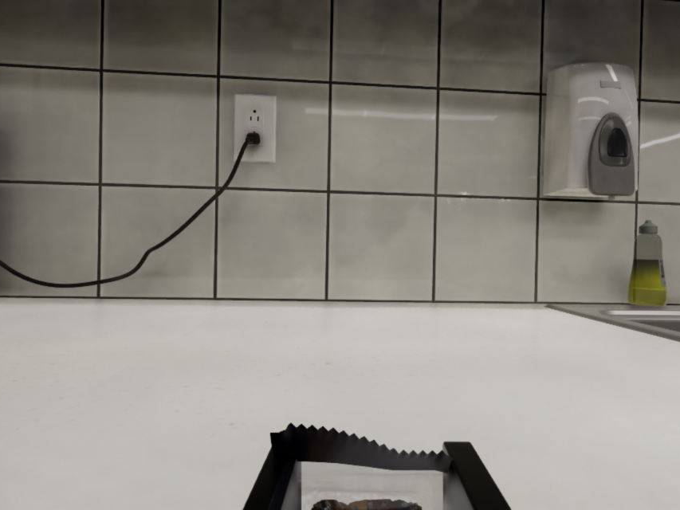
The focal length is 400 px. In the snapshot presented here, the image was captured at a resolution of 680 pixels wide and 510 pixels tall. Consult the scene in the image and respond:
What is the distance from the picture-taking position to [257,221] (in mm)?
744

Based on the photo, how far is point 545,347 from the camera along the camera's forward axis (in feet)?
1.319

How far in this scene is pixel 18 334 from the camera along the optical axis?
1.422ft

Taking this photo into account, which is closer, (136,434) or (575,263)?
(136,434)

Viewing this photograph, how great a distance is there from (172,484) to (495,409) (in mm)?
175

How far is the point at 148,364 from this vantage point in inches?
12.86

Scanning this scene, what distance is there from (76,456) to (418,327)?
385 mm

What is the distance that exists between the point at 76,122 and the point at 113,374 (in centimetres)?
61.3

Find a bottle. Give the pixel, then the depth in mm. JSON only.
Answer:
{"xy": [648, 272], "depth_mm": 713}

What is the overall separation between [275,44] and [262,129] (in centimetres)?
15.9

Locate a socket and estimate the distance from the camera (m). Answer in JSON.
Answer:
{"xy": [268, 113], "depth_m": 0.737}

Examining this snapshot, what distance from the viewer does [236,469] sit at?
0.563 feet

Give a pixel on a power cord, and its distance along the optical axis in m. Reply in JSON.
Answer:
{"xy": [93, 283], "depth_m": 0.666}

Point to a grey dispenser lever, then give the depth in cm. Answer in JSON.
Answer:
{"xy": [607, 155], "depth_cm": 65.5}

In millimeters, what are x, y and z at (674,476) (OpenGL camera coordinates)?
(142, -94, -165)

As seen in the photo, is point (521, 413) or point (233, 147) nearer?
point (521, 413)

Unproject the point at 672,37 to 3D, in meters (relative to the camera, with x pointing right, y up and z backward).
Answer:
(0.658, 0.432, -0.769)

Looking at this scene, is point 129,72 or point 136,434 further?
point 129,72

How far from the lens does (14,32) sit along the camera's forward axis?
0.727 metres

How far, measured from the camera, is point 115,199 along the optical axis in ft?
2.415

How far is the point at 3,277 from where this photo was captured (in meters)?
0.731
